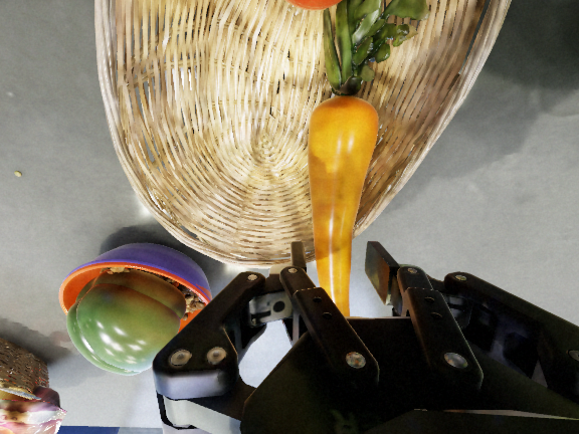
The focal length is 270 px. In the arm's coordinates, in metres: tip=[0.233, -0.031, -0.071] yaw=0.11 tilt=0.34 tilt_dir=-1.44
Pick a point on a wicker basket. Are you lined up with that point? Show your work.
Wicker basket: pixel (230, 107)
Where the gripper would land: (330, 242)
Offset right in the image ≈ -0.065 m
Offset up in the image ≈ 0.075 m
Image right, in the arm's axes = (cos(yaw), sin(yaw)) = (cos(0.11), sin(0.11)) = (0.994, 0.110)
Image up, in the arm's axes = (-sin(yaw), cos(yaw)) = (-0.110, 0.994)
Move = offset right · image right + offset up · image up = -0.065 · (0.994, 0.110) + 0.075 · (-0.110, 0.994) = (-0.073, 0.067) m
New position = tip + move = (0.233, -0.031) + (-0.073, 0.067) = (0.160, 0.036) m
Distance to move = √((-0.073)² + 0.067²) = 0.099 m
Lined up (within 0.02 m)? 0.099 ≥ 0.02, so no
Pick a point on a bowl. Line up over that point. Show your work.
Bowl: pixel (69, 290)
Where the gripper would land: (330, 242)
Offset right in the image ≈ -0.222 m
Offset up in the image ≈ -0.069 m
Image right, in the arm's axes = (cos(yaw), sin(yaw)) = (cos(0.11), sin(0.11)) = (0.994, 0.110)
Image up, in the arm's axes = (-sin(yaw), cos(yaw)) = (-0.110, 0.994)
Move = offset right · image right + offset up · image up = -0.222 · (0.994, 0.110) + (-0.069) · (-0.110, 0.994) = (-0.213, -0.093) m
New position = tip + move = (0.233, -0.031) + (-0.213, -0.093) = (0.020, -0.124) m
Distance to move = √((-0.213)² + (-0.093)²) = 0.232 m
Lined up to begin with (within 0.02 m)? 0.232 ≥ 0.02, so no
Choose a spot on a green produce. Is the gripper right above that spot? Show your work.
Green produce: pixel (125, 337)
Where the gripper would land: (330, 242)
Offset right in the image ≈ -0.153 m
Offset up in the image ≈ -0.072 m
Image right, in the arm's axes = (cos(yaw), sin(yaw)) = (cos(0.11), sin(0.11)) = (0.994, 0.110)
Image up, in the arm's axes = (-sin(yaw), cos(yaw)) = (-0.110, 0.994)
Move = offset right · image right + offset up · image up = -0.153 · (0.994, 0.110) + (-0.072) · (-0.110, 0.994) = (-0.144, -0.088) m
New position = tip + move = (0.233, -0.031) + (-0.144, -0.088) = (0.089, -0.119) m
Distance to move = √((-0.144)² + (-0.088)²) = 0.169 m
Lined up (within 0.02 m)? 0.169 ≥ 0.02, so no
